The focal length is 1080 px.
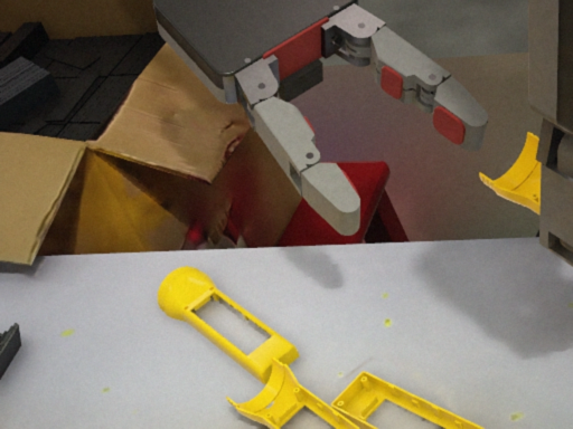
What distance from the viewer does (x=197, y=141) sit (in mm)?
1162

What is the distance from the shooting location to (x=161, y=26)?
3.000 feet

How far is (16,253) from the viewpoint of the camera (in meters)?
1.079

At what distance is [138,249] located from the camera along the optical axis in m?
1.227

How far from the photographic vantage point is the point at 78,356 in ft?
3.221

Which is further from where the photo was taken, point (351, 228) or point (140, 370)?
point (140, 370)

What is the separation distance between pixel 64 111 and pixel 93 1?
19.3 centimetres

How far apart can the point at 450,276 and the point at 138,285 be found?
307 millimetres

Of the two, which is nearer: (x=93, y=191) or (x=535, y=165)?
(x=535, y=165)

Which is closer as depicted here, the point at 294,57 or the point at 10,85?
the point at 294,57

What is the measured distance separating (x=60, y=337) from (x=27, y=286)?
0.337 feet

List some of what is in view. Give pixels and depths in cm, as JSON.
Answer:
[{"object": "yellow casing", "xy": [176, 293], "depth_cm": 97.3}, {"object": "black panels", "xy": [111, 56], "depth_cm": 139.1}]

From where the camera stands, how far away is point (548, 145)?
23.65 inches

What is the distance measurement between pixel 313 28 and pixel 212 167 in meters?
0.299

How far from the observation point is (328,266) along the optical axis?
972 mm

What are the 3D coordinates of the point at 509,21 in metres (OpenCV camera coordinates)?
(0.537, -0.465, 2.596)

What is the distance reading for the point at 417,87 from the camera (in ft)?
2.841

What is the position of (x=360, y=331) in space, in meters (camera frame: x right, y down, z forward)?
(0.062, 0.097, 0.897)
